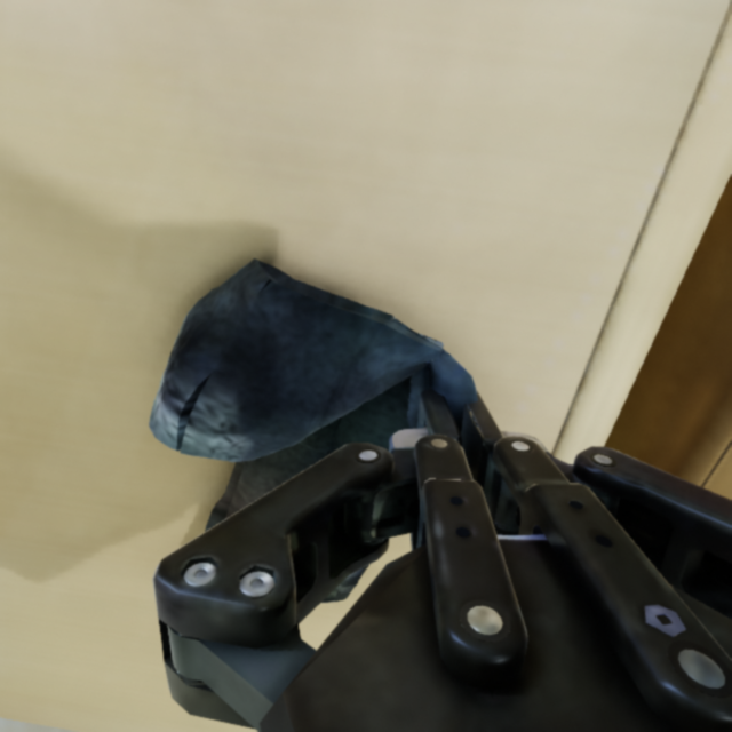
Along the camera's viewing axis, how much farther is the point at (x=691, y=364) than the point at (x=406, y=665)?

approximately 21.3 cm

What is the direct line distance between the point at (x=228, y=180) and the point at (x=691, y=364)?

approximately 26.6 cm

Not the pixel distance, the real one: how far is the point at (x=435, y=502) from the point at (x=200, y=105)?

approximately 14.7 cm

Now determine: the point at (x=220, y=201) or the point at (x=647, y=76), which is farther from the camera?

the point at (x=220, y=201)

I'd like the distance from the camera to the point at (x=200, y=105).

approximately 16.2 cm

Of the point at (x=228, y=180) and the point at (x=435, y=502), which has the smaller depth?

the point at (x=435, y=502)

